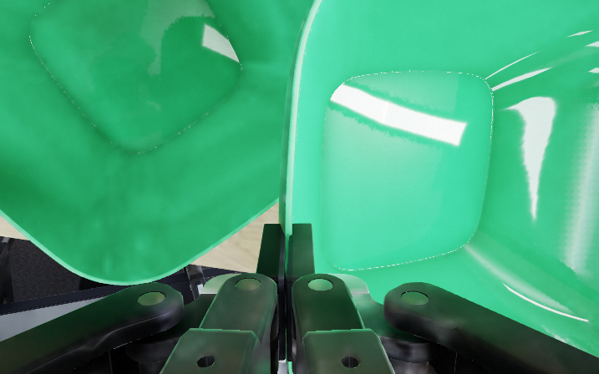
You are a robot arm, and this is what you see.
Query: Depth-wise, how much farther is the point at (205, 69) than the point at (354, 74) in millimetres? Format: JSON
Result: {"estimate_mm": 90}
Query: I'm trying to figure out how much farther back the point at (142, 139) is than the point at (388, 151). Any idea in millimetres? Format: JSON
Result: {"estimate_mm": 70}
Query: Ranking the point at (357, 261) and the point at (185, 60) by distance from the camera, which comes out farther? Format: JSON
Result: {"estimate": "point at (185, 60)"}
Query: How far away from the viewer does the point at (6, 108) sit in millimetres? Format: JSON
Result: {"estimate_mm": 238}
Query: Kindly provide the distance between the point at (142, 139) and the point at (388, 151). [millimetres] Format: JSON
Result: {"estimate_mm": 164}
